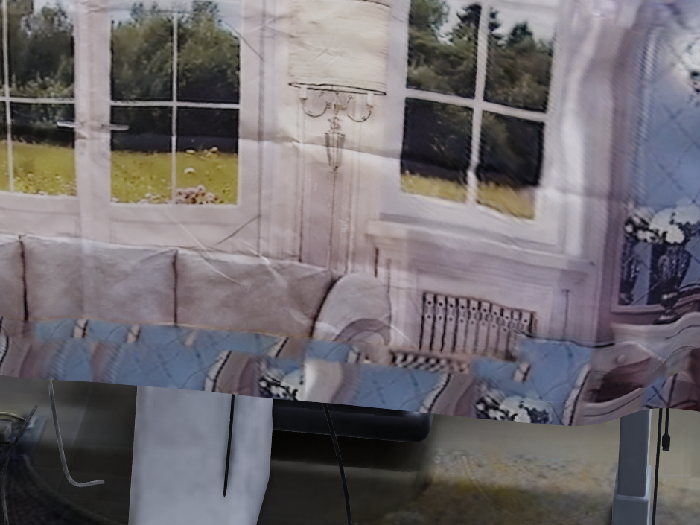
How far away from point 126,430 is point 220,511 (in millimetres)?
344

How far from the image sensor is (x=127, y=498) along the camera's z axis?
3.93m

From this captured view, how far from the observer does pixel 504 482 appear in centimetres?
393.6

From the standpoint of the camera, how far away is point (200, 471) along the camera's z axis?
12.481 feet

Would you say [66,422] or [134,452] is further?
[66,422]

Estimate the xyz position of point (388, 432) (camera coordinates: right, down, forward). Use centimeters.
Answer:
(6.3, 27.9, 392.6)

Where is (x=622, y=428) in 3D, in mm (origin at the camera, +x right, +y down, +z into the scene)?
(377, 229, 3296)

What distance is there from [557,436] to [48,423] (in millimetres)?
869

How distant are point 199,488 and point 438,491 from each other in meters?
0.40

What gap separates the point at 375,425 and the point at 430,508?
16.3 cm

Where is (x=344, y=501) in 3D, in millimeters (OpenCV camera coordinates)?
(-9, 391, 3911)

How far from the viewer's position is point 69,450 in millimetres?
4039

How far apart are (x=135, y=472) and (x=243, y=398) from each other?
8.44 inches

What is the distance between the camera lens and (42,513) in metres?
3.91

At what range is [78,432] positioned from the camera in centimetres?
407.7

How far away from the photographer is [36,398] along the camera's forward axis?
4157mm

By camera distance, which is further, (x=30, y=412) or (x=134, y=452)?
(x=30, y=412)

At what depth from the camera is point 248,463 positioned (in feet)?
12.48

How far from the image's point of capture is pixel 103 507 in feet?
12.85

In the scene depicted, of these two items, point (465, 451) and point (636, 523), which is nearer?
point (636, 523)

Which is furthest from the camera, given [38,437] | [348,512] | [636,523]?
[38,437]

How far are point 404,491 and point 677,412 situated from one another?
505 mm

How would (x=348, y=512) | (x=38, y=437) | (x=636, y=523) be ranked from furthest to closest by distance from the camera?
(x=38, y=437)
(x=348, y=512)
(x=636, y=523)
